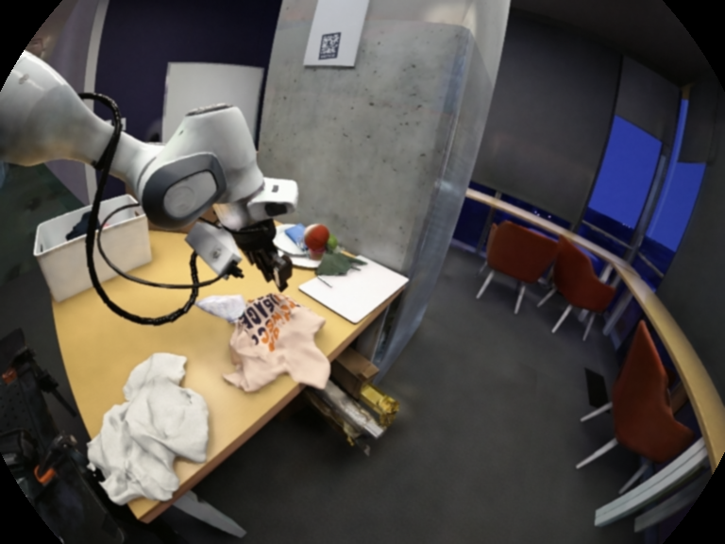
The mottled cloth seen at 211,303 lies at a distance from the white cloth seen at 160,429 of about 13.4 inches.
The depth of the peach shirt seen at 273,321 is 21.1 inches.
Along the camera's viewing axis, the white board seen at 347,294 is 29.7 inches out.
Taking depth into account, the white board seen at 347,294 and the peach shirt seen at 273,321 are 10.4 inches apart.
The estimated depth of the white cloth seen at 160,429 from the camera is 11.9 inches.
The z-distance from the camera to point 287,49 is 31.0 inches.
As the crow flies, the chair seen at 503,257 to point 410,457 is 64.3 inches.
